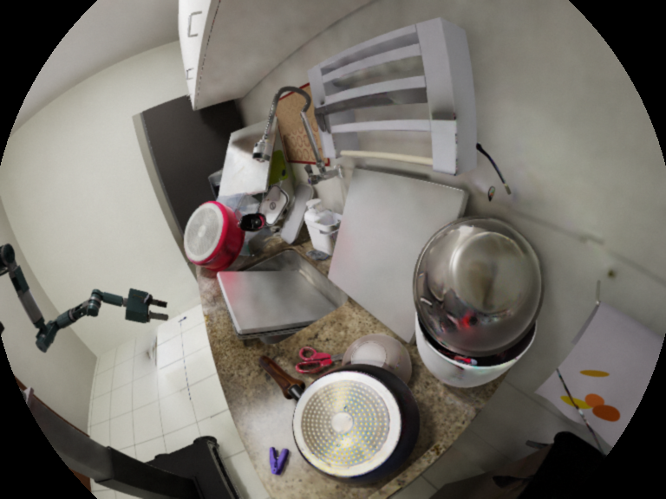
What's the distance from my viewpoint to the purple clip at (275, 464) (millimeters)? Reply in plain English. Looks like 293 mm.
What's the distance from my viewpoint to the steel mixing bowl at (497, 271) (millimeters)? Reply in plain English. Looks like 266 mm.
What's the distance from my viewpoint to the baking tray at (284, 300) (millimeters)? Reply in plain English. Looks like 771 mm.
